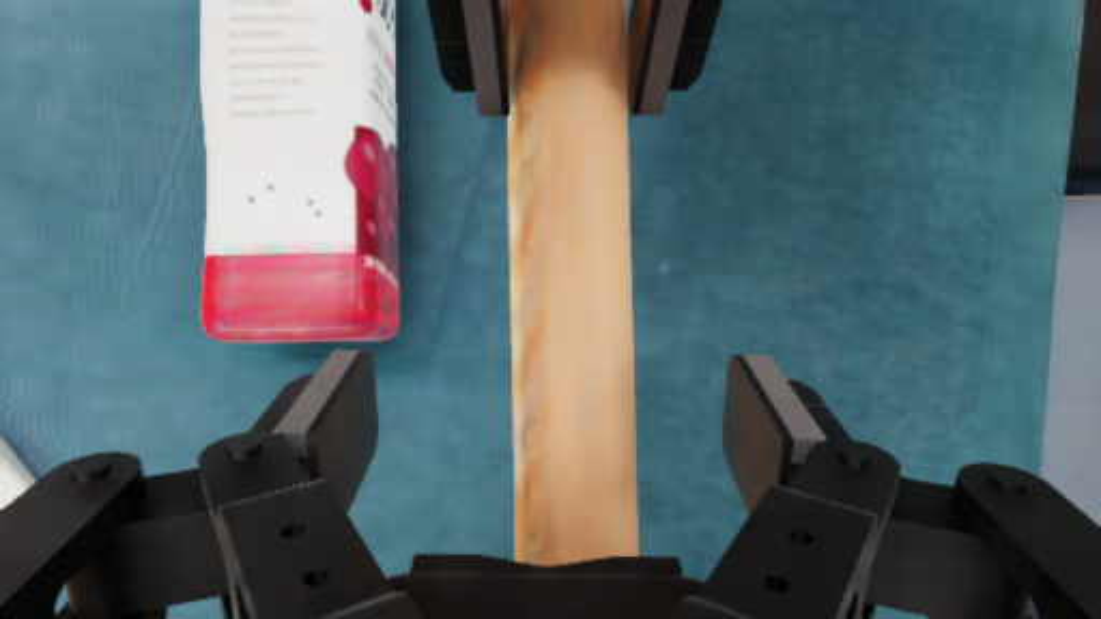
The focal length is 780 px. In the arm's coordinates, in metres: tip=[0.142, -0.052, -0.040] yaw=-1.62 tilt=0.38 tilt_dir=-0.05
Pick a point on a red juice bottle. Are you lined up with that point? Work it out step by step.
Red juice bottle: pixel (304, 170)
Spot straight below the gripper: (550, 389)
Error right in the picture ≈ -0.082 m
Error up in the picture ≈ 0.066 m
Picture right, in the arm's axes = (cos(yaw), sin(yaw)) = (cos(-1.62), sin(-1.62)) = (-0.049, -0.999)
Picture up, in the arm's axes = (-sin(yaw), cos(yaw)) = (0.999, -0.049)
Move = error right × picture right + error up × picture up = -0.082 × (-0.049, -0.999) + 0.066 × (0.999, -0.049) = (0.070, 0.079) m
Target = tip + move = (0.142, -0.052) + (0.070, 0.079) = (0.212, 0.027) m
Distance to move = √(0.070² + 0.079²) = 0.106 m
Lined up (within 0.02 m)? 0.106 ≥ 0.02, so no
